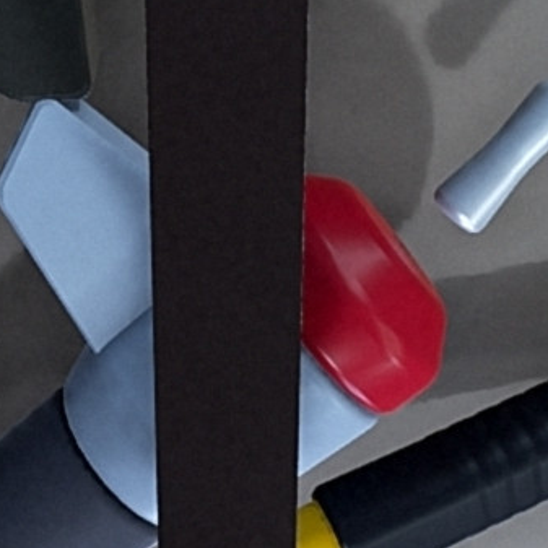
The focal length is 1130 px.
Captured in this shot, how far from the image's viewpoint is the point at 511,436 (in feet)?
0.89

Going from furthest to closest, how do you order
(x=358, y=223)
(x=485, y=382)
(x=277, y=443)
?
1. (x=485, y=382)
2. (x=358, y=223)
3. (x=277, y=443)

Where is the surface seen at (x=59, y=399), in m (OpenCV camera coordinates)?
(-0.049, 0.029, 0.257)

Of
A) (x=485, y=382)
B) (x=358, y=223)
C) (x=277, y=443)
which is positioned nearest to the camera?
(x=277, y=443)

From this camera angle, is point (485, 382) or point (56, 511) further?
point (485, 382)

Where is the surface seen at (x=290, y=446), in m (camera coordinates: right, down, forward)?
(0.002, 0.026, 0.167)

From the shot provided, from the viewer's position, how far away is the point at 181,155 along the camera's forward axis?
15.8 cm

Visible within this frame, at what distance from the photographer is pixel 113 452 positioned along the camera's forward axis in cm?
23.9

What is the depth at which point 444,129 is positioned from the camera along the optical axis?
0.28m

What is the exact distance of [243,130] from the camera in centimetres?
15.7

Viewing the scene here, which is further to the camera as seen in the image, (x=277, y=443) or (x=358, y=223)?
(x=358, y=223)

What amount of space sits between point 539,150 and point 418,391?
0.06m

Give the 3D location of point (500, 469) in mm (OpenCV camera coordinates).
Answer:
(54, 47, 270)

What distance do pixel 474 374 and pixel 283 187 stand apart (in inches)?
6.49

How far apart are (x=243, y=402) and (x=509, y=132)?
10.3 centimetres

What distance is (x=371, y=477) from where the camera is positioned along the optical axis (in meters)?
0.27

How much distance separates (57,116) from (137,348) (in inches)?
1.99

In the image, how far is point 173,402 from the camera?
167 mm

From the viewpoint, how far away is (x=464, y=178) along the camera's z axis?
243 mm

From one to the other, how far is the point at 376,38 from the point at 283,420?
132 mm

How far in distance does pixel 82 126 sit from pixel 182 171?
7.4 cm

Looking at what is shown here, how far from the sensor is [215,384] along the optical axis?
0.17m
